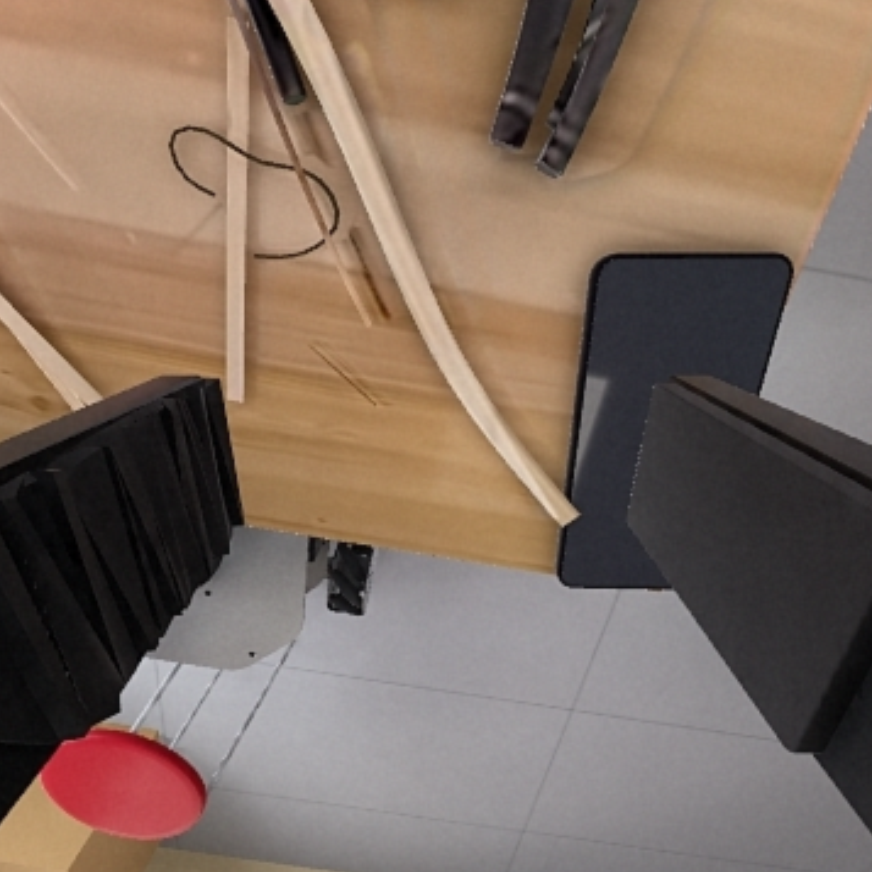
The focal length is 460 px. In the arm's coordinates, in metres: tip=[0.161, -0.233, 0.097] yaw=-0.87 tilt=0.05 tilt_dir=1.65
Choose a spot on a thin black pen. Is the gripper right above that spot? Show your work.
Thin black pen: at (269, 20)
Where the gripper would land: (448, 348)
Offset right in the image ≈ -0.060 m
Offset up in the image ≈ 0.106 m
Image right, in the arm's axes = (cos(yaw), sin(yaw)) = (cos(-0.87), sin(-0.87)) = (0.645, -0.764)
Image up, in the arm's axes = (-sin(yaw), cos(yaw)) = (0.764, 0.645)
Move = offset right × image right + offset up × image up = -0.060 × (0.645, -0.764) + 0.106 × (0.764, 0.645) = (0.042, 0.114) m
New position = tip + move = (0.161, -0.233) + (0.042, 0.114) = (0.203, -0.119) m
Length of the move = √(0.042² + 0.114²) = 0.121 m
Lined up (within 0.02 m)? 0.121 ≥ 0.02, so no
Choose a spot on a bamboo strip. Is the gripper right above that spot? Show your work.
Bamboo strip: at (235, 323)
Where the gripper would land: (448, 348)
Offset right in the image ≈ -0.091 m
Offset up in the image ≈ 0.010 m
Image right, in the arm's axes = (cos(yaw), sin(yaw)) = (cos(-0.87), sin(-0.87)) = (0.645, -0.764)
Image up, in the arm's axes = (-sin(yaw), cos(yaw)) = (0.764, 0.645)
Move = offset right × image right + offset up × image up = -0.091 × (0.645, -0.764) + 0.010 × (0.764, 0.645) = (-0.051, 0.076) m
New position = tip + move = (0.161, -0.233) + (-0.051, 0.076) = (0.110, -0.157) m
Length of the move = √((-0.051)² + 0.076²) = 0.092 m
Lined up (within 0.02 m)? 0.092 ≥ 0.02, so no
